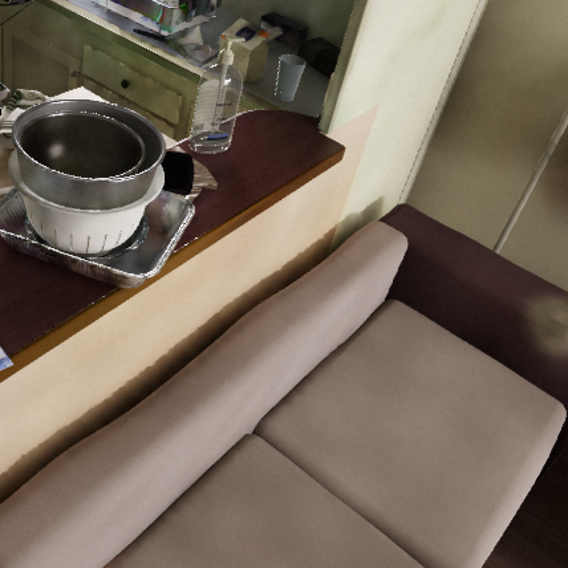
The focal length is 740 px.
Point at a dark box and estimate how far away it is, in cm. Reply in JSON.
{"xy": [296, 28], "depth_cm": 263.2}
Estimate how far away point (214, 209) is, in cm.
152.2
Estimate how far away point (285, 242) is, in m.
2.017
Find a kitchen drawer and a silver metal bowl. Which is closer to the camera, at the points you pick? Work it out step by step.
Kitchen drawer: at (96, 65), depth ≈ 269.2 cm
Silver metal bowl: at (78, 191), depth ≈ 116.0 cm
Depths: 116.0 < 269.2
Closer to the camera: silver metal bowl
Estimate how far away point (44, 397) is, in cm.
141.2
